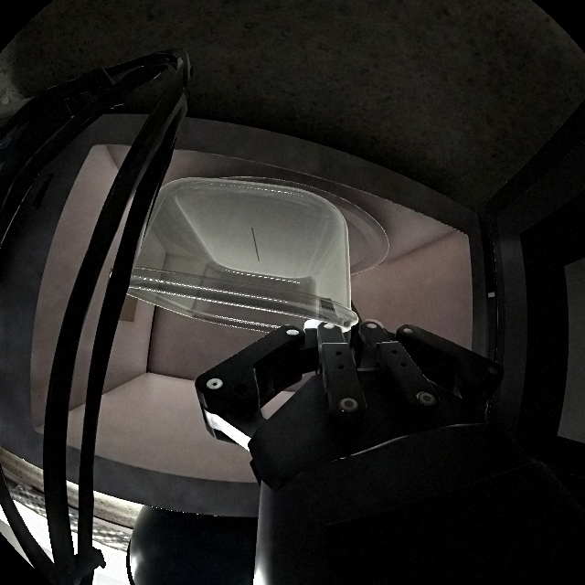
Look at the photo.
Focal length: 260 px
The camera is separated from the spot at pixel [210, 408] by 8.1 cm.
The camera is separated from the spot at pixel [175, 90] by 3.8 cm.
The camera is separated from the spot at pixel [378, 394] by 8.3 cm.
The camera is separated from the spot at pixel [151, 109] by 15.7 cm.
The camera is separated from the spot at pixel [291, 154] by 16.0 cm.
